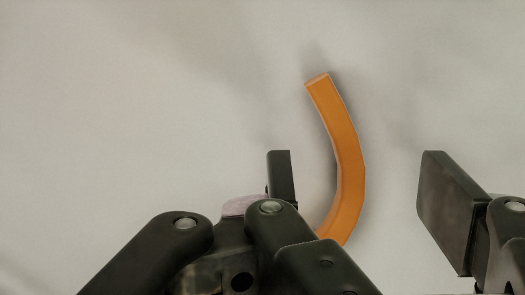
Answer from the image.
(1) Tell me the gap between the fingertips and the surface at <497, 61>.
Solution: 6.4 cm
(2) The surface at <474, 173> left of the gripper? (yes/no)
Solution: no
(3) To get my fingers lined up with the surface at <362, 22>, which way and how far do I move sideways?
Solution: right: 0.5 cm
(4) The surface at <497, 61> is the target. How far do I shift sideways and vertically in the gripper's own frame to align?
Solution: right: 5.0 cm, up: 3.3 cm
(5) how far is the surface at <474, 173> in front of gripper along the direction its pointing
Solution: 1.6 cm
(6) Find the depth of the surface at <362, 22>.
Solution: 17.7 cm
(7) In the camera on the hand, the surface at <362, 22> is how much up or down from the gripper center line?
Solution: up: 4.5 cm
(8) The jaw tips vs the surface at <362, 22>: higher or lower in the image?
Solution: lower
